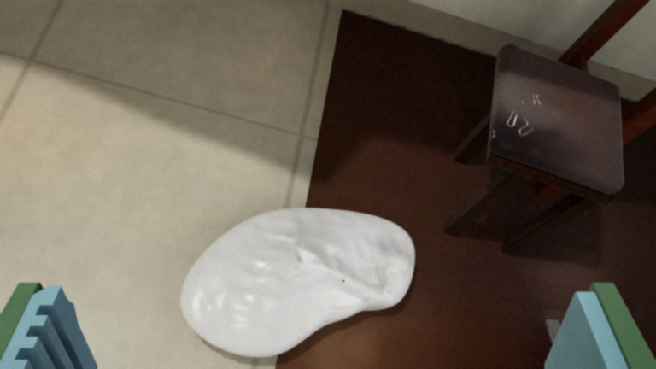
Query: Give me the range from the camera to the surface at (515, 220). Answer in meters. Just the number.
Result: 1.4
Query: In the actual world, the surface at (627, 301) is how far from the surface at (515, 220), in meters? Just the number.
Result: 0.3
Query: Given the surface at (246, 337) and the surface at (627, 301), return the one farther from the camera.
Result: surface at (627, 301)
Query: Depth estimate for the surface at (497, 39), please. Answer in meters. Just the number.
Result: 1.6
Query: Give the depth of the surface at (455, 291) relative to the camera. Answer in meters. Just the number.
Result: 1.3
